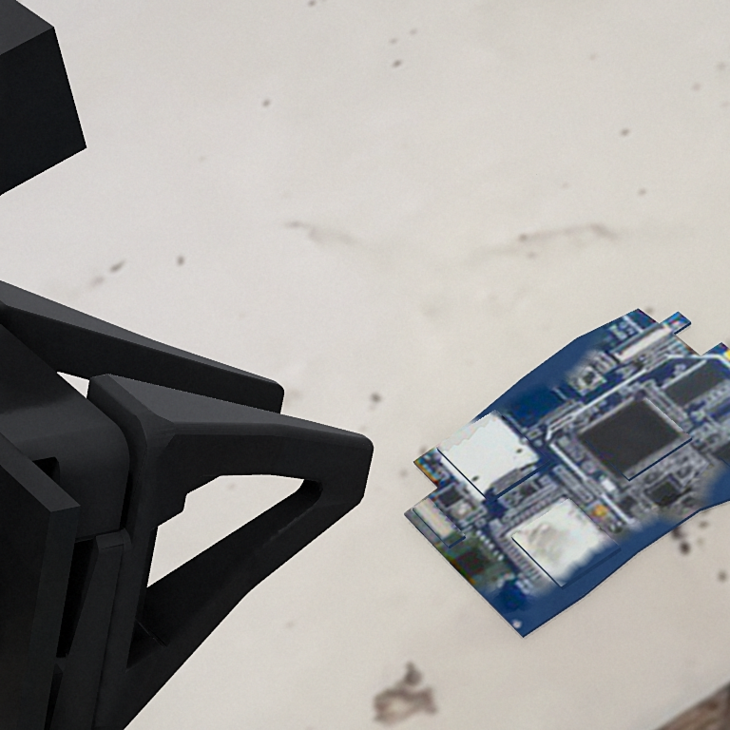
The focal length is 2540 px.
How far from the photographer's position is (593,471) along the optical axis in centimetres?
68.6

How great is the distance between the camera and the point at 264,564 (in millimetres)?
495

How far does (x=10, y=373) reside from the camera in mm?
457

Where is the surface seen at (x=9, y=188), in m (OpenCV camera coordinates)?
(-0.058, -0.029, 0.414)

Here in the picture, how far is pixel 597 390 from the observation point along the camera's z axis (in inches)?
27.86

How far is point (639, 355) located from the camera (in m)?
0.713

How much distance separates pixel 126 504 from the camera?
0.447m

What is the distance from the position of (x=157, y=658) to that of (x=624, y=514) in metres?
0.229

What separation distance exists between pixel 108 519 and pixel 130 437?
1.5 cm

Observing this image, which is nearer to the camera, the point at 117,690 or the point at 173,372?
the point at 117,690

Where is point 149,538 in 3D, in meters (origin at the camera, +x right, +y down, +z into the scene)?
(-0.039, 0.032, 0.464)

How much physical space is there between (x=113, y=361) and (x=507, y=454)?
22.0 centimetres

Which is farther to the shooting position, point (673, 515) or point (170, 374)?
point (673, 515)

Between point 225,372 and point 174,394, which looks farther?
point 225,372

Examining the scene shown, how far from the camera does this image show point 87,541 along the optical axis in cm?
44.6

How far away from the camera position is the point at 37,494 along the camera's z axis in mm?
416

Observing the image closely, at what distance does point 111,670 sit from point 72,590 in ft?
0.058
